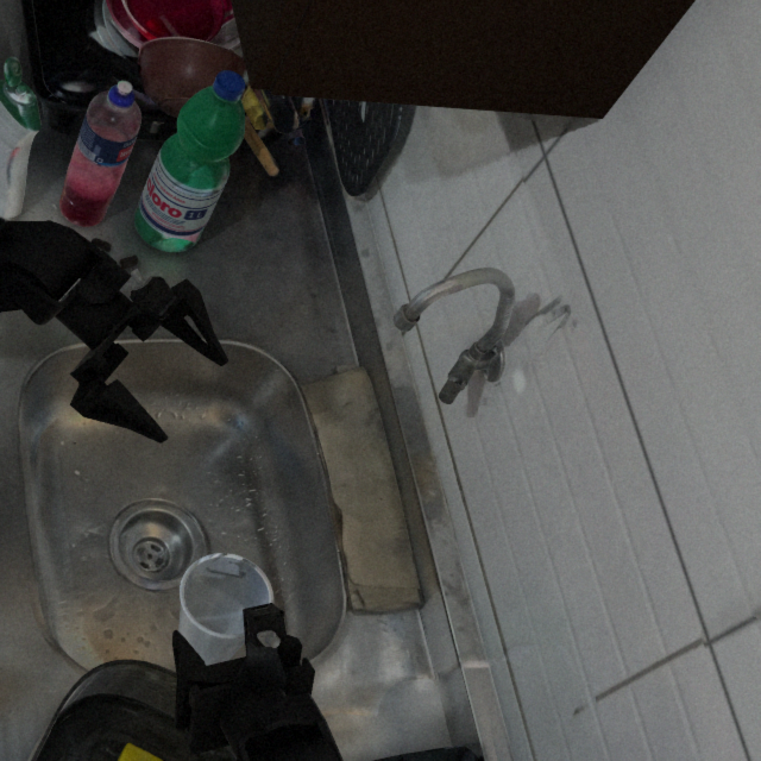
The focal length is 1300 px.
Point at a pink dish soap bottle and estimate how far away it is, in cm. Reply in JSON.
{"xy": [104, 124], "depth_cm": 148.0}
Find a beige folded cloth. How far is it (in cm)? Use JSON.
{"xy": [365, 476], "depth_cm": 160.5}
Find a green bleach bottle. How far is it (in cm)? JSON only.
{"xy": [192, 201], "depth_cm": 157.7}
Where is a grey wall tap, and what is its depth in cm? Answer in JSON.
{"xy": [497, 358], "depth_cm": 143.2}
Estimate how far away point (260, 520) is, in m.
1.677
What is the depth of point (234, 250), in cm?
170.6
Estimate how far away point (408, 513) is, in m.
1.578
